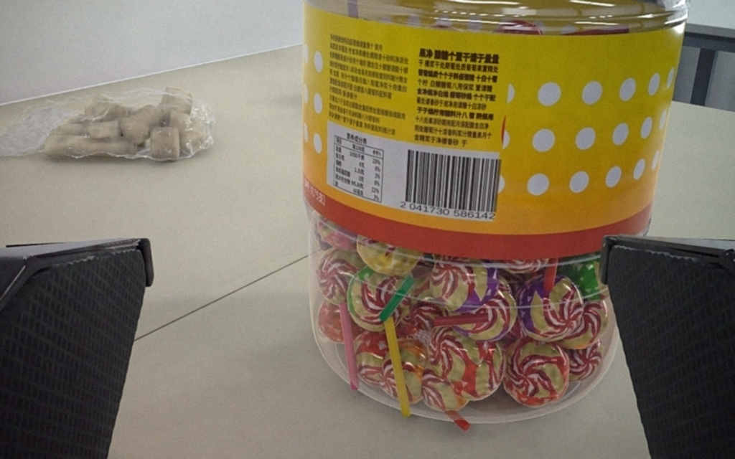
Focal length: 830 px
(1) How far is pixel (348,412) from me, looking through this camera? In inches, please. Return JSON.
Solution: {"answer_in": 13}
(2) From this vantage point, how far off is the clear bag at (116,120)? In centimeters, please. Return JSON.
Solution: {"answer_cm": 60}
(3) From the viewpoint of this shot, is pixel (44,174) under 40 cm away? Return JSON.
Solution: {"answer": false}
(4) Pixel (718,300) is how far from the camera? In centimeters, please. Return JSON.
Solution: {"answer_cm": 6}
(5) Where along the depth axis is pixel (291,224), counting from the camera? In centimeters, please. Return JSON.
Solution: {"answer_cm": 51}
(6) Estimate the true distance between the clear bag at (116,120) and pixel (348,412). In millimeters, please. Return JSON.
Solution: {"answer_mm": 353}
